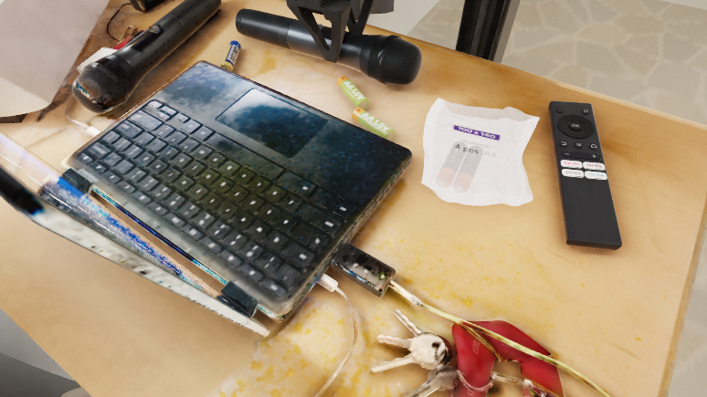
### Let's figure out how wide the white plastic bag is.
9.0 cm or so.

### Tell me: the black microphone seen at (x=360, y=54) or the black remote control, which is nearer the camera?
The black remote control, it seems.

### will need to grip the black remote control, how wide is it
Approximately 4.2 cm.

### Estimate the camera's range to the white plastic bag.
It's about 36.4 cm away.

